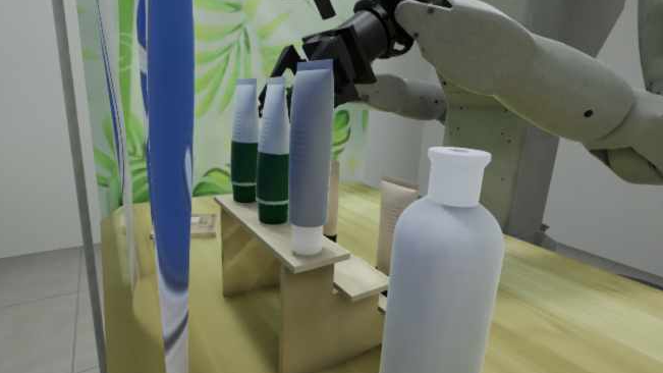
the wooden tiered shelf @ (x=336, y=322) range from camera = 0.302 m
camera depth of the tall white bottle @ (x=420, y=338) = 0.199 m
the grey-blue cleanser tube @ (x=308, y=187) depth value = 0.240 m
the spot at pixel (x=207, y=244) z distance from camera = 0.544 m
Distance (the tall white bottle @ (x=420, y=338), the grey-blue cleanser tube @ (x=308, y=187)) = 0.117 m
